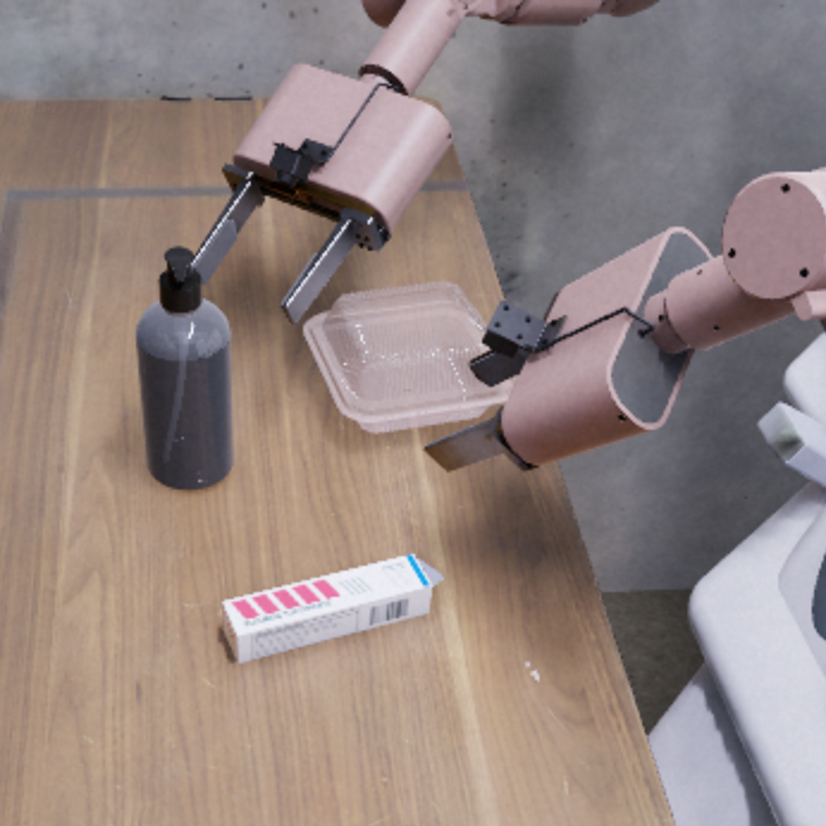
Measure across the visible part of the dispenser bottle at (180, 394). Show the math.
Real span ~ 6.7 cm
Opposite edges: (141, 395), (231, 393)
Apparent span = sqrt((231 - 141)**2 + (395 - 393)**2) = 90 px
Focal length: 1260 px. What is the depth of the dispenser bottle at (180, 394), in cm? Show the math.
Distance = focal length * real span / apparent span = 1260 * 6.7 / 90 = 93.8 cm
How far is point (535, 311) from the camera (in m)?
1.745
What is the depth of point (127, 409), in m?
1.062
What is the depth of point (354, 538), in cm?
95.3
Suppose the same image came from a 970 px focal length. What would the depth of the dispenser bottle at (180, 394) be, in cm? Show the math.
Distance = focal length * real span / apparent span = 970 * 6.7 / 90 = 72.2 cm
